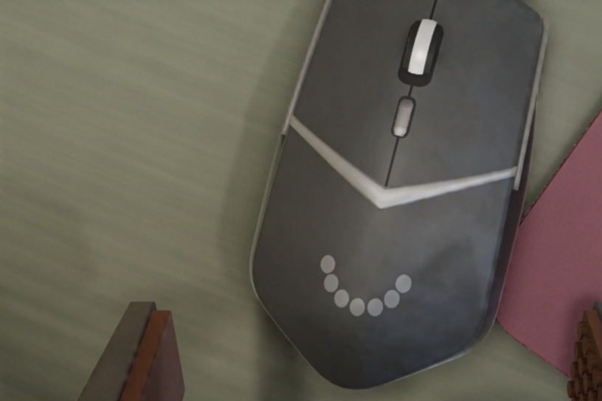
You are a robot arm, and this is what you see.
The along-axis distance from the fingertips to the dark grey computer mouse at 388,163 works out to 3.7 centimetres.
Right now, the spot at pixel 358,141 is 4.5 centimetres from the gripper tips.
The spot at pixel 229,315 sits 22.1 centimetres from the camera.
